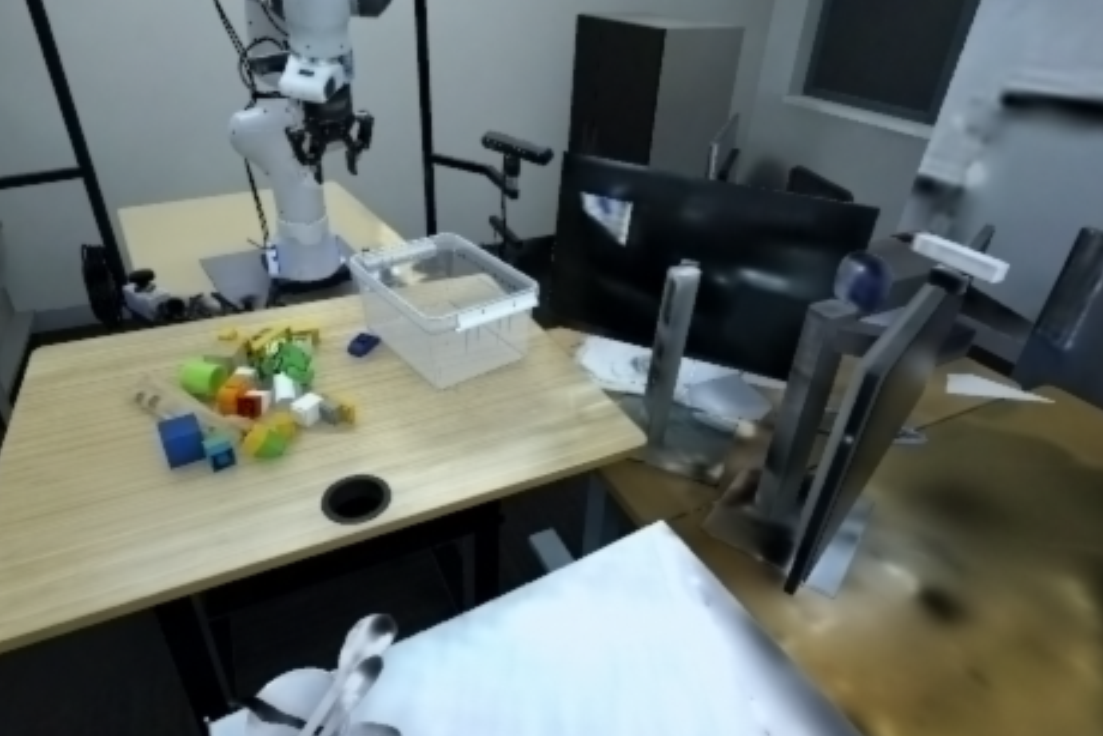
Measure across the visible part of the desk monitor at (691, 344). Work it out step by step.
Real size ≈ 53.2 cm
Edges: (669, 471), (721, 180)
Size in the image = √((721 - 669)² + (471 - 180)²) = 296 px
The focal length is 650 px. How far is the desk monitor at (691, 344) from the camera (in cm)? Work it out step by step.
Depth = focal length × real size / size in the image = 650 × 53.2 / 296 = 116.8 cm
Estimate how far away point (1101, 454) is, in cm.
131.0
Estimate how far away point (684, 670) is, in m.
0.581
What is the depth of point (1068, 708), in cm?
85.3
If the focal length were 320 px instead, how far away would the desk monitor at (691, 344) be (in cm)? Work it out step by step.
Depth = focal length × real size / size in the image = 320 × 53.2 / 296 = 57.5 cm
